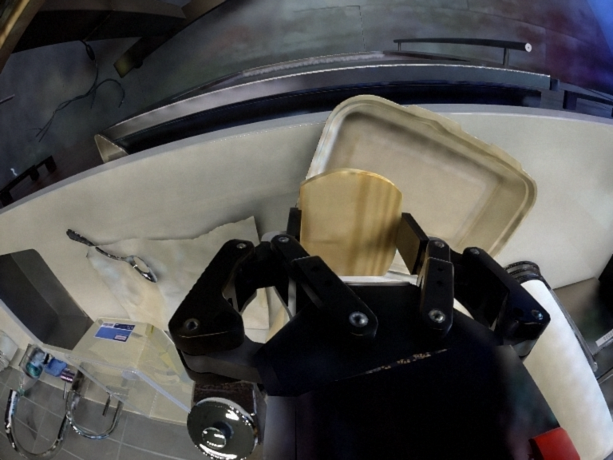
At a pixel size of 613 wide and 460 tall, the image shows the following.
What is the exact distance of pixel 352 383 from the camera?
0.044 metres

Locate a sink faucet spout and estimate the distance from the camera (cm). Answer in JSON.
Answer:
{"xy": [65, 428], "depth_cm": 43.4}

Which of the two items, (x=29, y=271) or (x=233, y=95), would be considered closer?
(x=233, y=95)

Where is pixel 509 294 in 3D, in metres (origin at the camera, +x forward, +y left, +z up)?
(0.090, -0.082, -0.026)

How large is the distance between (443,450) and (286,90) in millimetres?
299

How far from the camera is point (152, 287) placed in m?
0.355

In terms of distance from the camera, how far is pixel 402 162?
257 mm

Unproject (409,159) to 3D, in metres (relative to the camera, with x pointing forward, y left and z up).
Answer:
(0.254, -0.100, 0.069)

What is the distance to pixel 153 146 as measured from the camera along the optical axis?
29.6 cm

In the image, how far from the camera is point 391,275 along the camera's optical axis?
281 mm

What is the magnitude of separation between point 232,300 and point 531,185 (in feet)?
0.969

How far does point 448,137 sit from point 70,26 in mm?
656

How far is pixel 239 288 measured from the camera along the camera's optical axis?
12.6 cm

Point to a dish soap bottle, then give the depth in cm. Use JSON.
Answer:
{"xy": [26, 378], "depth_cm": 52.4}

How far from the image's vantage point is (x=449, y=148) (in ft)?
0.793

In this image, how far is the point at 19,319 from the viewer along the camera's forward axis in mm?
562

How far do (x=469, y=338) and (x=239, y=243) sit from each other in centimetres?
9.8

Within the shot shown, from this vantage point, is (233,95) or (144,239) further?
(144,239)

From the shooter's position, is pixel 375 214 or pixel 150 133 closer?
pixel 375 214
